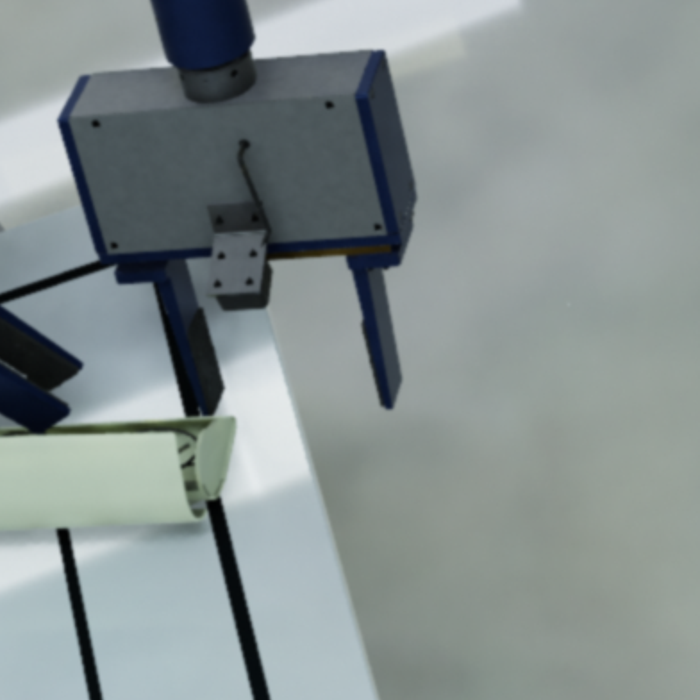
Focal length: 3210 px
Operator: From the camera, how far is pixel x=281, y=33? Reply in plain English.
Robot: Its depth is about 302 centimeters.
Operator: i need the depth for pixel x=304, y=77
Reply in plain English.
Robot: Looks like 151 centimeters.
Operator: Depth of pixel x=466, y=50 from the viewer? Reply in plain English.
Robot: Pixel x=466, y=50 sits about 294 centimeters away.
Operator: What's the camera depth reading for pixel x=691, y=352? Reply in plain English.
Robot: 263 centimeters.
Operator: What's the camera's distance to pixel x=629, y=620? Reply in plain English.
Robot: It's roughly 247 centimeters from the lens.
Operator: Tell me how far it is between pixel x=281, y=33 and pixel x=304, y=77. Reply in plain English.
Robot: Straight line: 152 centimeters.
